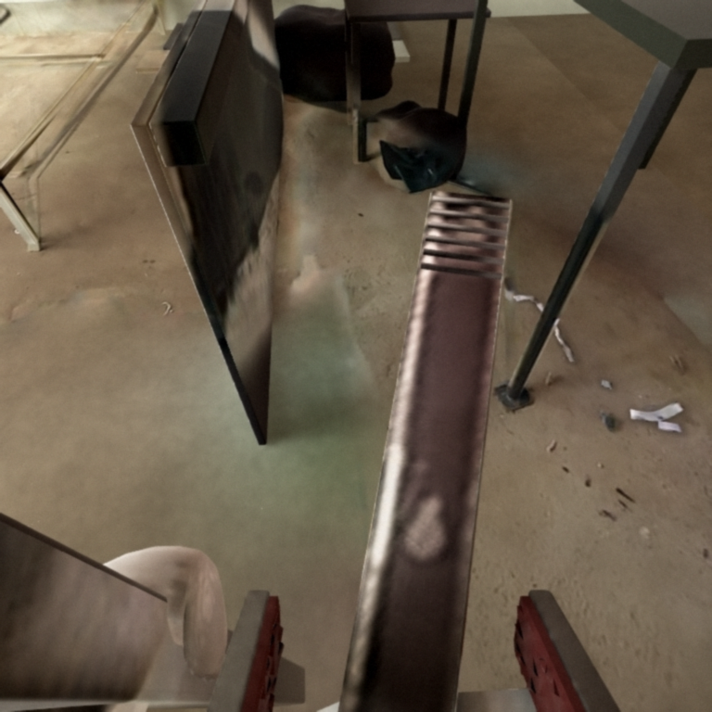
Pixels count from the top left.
- Next, the distance between the white offcut at pixel (676, 408) and the metal spring clamp at pixel (395, 586).
- Around 49.1 in.
- The metal spring clamp at pixel (395, 586) closer than 3 in to the lens?
- No.
- What's the z-distance of the white offcut at pixel (676, 408) from the camera?
- Somewhere near 42.2 in.
- I need to know: is the point at (684, 13) over 12 in from the camera?
- Yes.
- distance camera the point at (486, 222)
- That's 5.0 in.
- Compute the norm of the vector from the point at (386, 704) to the point at (77, 668).
- 2.4 in
